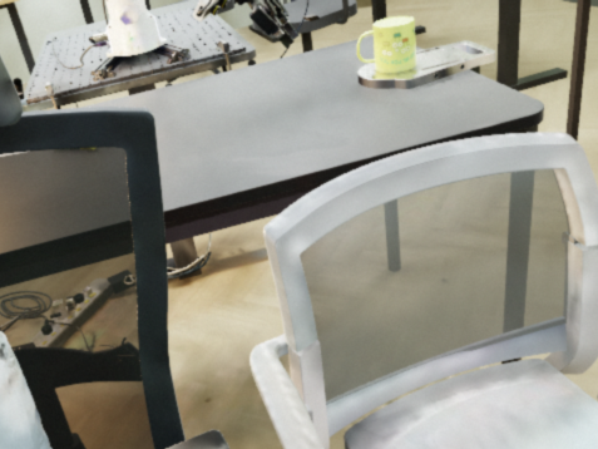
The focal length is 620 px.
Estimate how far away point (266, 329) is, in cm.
185.0
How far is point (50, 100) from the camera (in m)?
1.745
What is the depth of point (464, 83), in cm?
123.8
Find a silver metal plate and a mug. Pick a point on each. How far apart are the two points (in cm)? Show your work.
Silver metal plate: at (459, 59), depth ≈ 130.6 cm
Mug: at (388, 35), depth ≈ 127.2 cm
Difference in the image plane ≈ 16.3 cm
Depth difference = 130.6 - 127.2 = 3.4 cm
Distance = √(difference in the image plane² + depth difference²) = √(16.3² + 3.4²) = 16.7 cm
